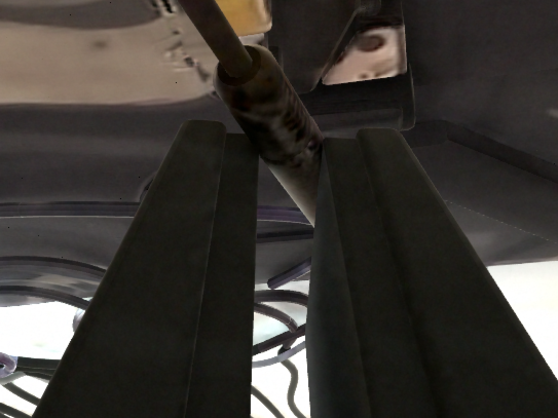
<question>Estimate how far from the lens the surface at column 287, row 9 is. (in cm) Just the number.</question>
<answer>12.6</answer>
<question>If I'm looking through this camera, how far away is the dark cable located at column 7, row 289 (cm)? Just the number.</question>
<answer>26.5</answer>
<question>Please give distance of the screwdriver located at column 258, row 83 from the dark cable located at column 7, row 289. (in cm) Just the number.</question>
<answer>23.1</answer>
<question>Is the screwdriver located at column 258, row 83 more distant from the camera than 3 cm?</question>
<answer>yep</answer>
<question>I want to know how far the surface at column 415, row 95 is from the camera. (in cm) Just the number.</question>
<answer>17.8</answer>
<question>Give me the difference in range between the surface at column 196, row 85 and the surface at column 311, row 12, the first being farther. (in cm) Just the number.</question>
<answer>4.6</answer>
